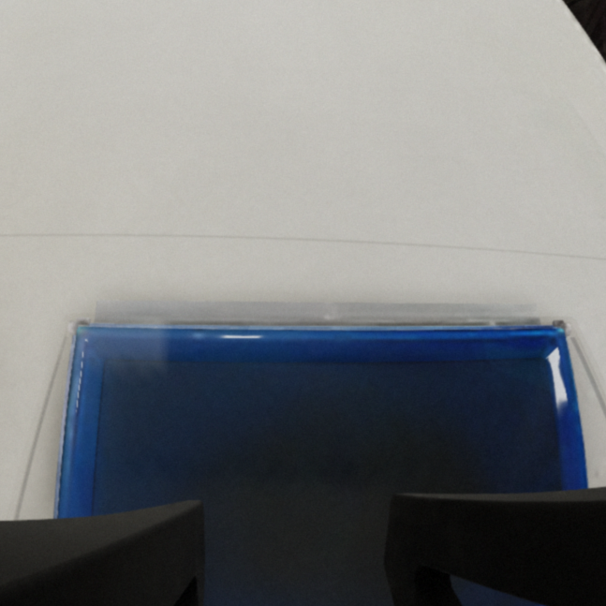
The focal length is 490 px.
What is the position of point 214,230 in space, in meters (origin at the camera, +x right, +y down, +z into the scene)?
(-0.027, -0.022, 0.148)

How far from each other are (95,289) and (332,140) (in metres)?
0.097

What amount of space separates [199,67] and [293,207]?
8.0cm

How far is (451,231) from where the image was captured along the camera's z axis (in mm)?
158

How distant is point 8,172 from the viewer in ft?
0.493

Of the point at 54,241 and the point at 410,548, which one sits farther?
the point at 54,241

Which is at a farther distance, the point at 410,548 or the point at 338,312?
the point at 338,312

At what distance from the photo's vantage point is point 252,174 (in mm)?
158

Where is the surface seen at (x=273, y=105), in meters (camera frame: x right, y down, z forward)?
(-0.010, -0.075, 0.173)

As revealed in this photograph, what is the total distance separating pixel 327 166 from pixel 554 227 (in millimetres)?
88

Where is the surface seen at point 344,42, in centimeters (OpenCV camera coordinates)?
(2.1, -11.5, 19.5)

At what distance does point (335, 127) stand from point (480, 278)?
7.5 cm

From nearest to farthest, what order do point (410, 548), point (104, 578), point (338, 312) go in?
point (104, 578) < point (410, 548) < point (338, 312)

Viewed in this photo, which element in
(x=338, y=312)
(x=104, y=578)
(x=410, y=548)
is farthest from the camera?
(x=338, y=312)

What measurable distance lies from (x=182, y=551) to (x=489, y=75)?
0.735ft

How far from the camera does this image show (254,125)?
0.552ft

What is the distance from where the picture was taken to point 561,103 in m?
0.198

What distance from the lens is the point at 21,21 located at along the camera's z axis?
19.1 cm

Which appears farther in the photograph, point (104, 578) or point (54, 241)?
point (54, 241)

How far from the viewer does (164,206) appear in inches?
5.90

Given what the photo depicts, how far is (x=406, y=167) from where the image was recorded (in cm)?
16.7

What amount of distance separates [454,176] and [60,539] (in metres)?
0.171

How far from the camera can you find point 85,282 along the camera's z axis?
136mm
